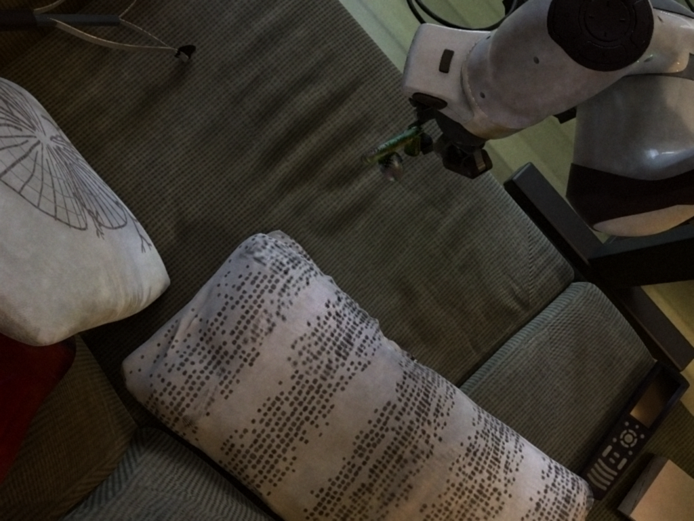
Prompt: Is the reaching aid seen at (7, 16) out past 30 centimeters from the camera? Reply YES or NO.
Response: YES

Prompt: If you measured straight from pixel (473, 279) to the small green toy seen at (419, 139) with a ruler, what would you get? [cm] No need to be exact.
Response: 31 centimeters

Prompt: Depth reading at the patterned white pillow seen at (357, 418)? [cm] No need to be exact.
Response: 76 centimeters

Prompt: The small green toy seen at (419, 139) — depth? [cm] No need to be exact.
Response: 76 centimeters

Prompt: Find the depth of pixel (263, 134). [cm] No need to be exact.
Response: 95 centimeters

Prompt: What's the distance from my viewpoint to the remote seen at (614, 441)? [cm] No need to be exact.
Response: 96 centimeters

